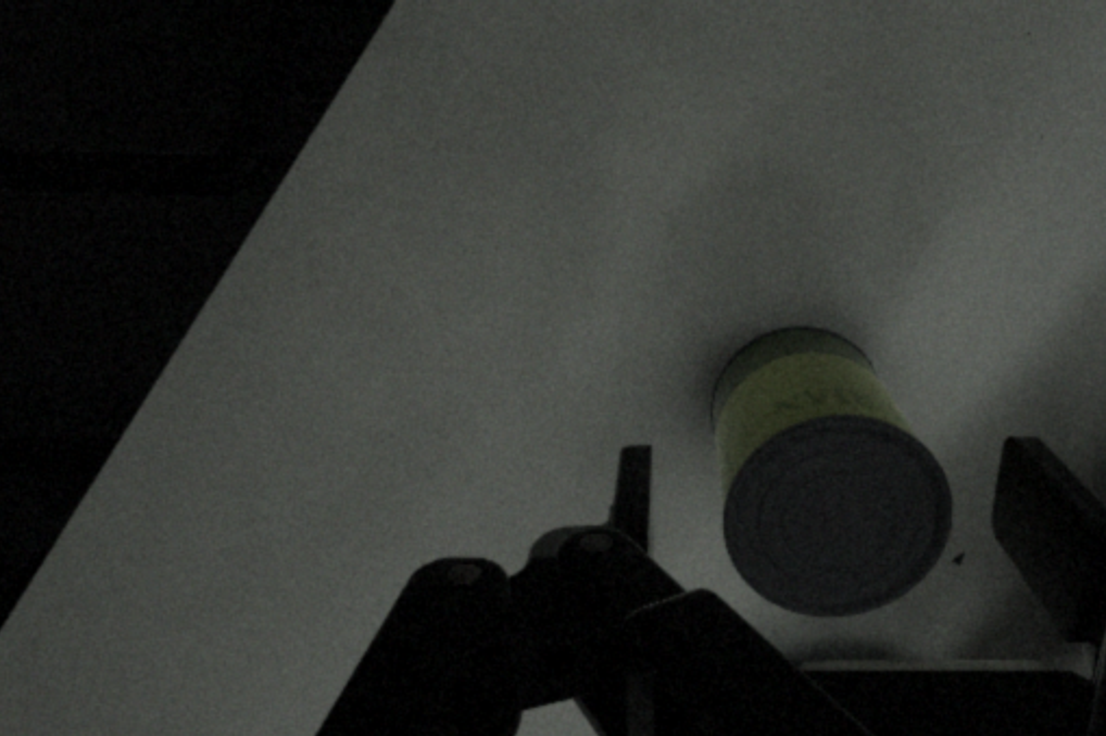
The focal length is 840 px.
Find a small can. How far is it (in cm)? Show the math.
Location: (794, 398)
Edges: (723, 537), (903, 416)
Apparent size = √((903 - 723)² + (537 - 416)²) = 217 px
Actual size ≈ 4.2 cm
Depth = focal length · actual size / apparent size = 840 · 4.2 / 217 = 16.3 cm
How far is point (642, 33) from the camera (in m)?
0.184
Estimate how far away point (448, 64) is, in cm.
18.8
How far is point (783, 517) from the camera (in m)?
0.162
